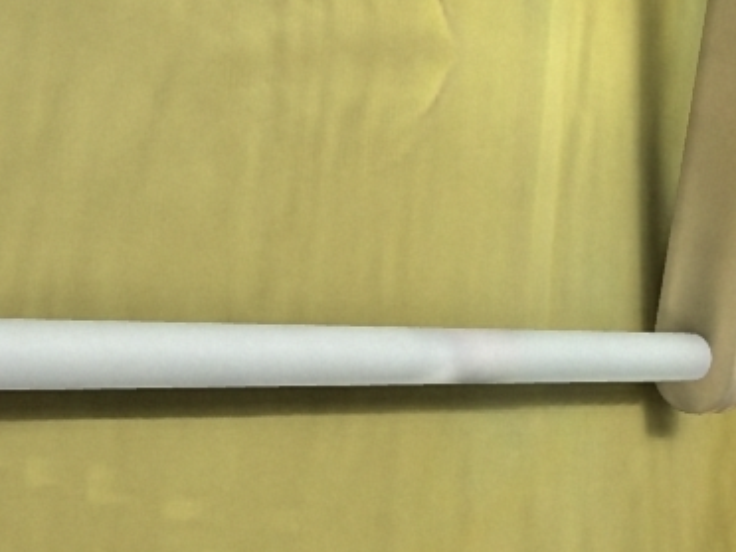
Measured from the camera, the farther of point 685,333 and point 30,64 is point 685,333.
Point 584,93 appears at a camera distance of 35.4 centimeters.
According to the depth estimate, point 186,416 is 26.9 centimeters from the camera.
